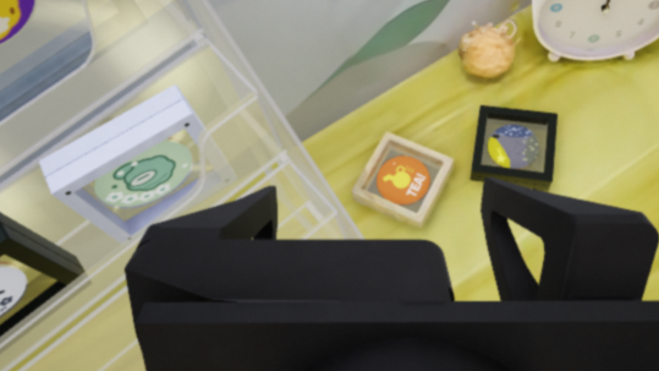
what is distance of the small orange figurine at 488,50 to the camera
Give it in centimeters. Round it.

52 cm.

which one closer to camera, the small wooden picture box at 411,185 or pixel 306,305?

Pixel 306,305.

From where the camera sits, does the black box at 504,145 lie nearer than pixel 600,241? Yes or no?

No.

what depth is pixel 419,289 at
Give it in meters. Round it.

0.12 m.

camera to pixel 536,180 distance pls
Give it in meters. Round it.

0.49 m.

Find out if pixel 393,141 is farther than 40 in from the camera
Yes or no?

No.

